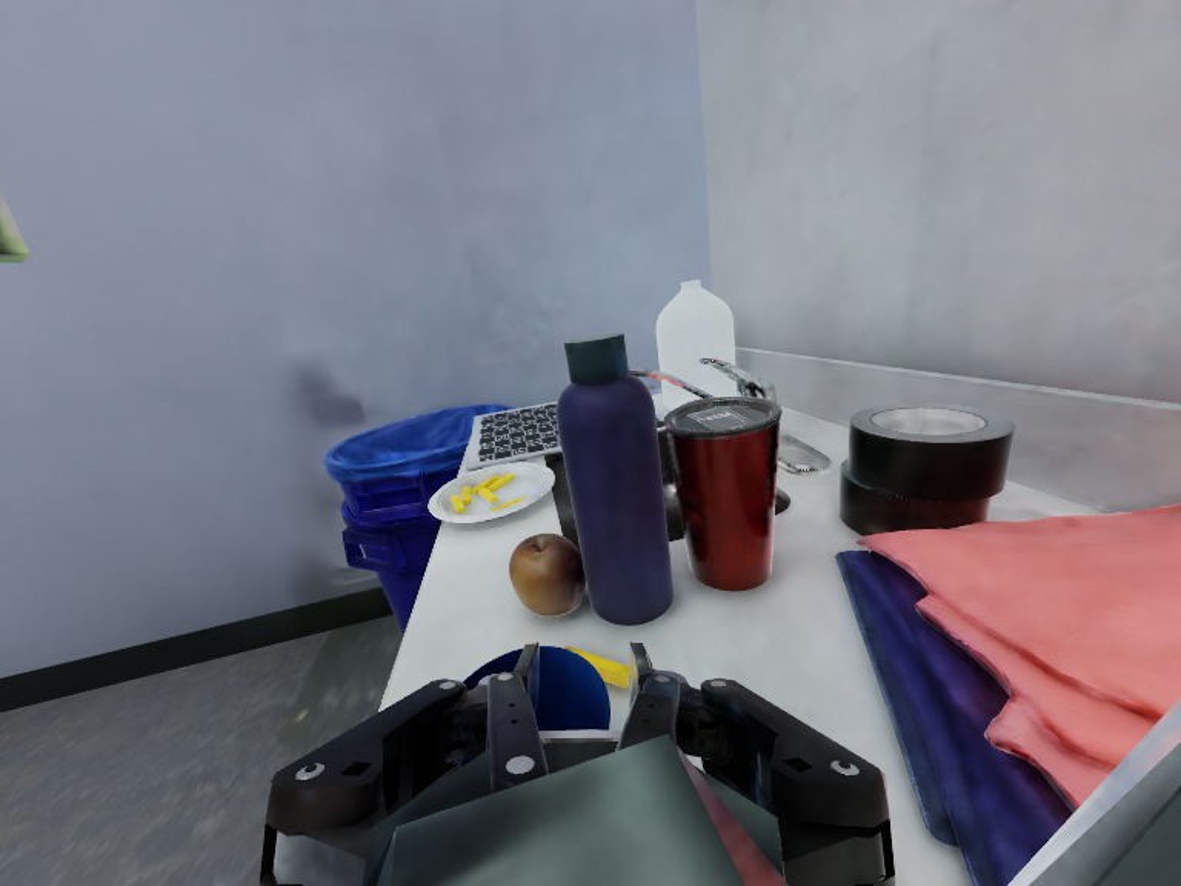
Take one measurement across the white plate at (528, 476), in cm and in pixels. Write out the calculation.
True size ~ 17.3 cm
Edges: (429, 509), (554, 477)
Size in the image = sqrt((554 - 429)**2 + (509 - 477)**2) = 129 px
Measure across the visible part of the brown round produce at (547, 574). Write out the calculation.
True size ~ 6.7 cm
Edges: (547, 534), (547, 616)
Size in the image = 616 - 534 = 82 px
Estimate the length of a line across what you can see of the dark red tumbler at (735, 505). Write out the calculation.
True size ~ 7.4 cm
Edges: (679, 511), (774, 502)
Size in the image = sqrt((774 - 679)**2 + (511 - 502)**2) = 95 px
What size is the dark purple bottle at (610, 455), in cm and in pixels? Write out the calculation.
True size ~ 22.2 cm
Edges: (595, 335), (632, 625)
Size in the image = sqrt((632 - 595)**2 + (625 - 335)**2) = 292 px
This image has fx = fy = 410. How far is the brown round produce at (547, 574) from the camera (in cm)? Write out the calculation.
Depth = focal length * true size / size in the image = 410 * 6.7 / 82 = 33.5 cm
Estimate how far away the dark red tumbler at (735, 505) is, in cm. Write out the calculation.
Depth = focal length * true size / size in the image = 410 * 7.4 / 95 = 31.9 cm
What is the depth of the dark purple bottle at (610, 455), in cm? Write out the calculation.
Depth = focal length * true size / size in the image = 410 * 22.2 / 292 = 31.2 cm
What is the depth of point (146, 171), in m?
1.20
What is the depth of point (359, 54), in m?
1.21
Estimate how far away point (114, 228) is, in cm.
122.6
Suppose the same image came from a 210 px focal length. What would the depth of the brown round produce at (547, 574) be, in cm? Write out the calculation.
Depth = focal length * true size / size in the image = 210 * 6.7 / 82 = 17.2 cm
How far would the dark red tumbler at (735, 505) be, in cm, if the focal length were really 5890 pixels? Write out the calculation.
Depth = focal length * true size / size in the image = 5890 * 7.4 / 95 = 458.8 cm
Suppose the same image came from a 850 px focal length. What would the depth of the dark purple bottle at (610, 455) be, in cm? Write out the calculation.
Depth = focal length * true size / size in the image = 850 * 22.2 / 292 = 64.6 cm
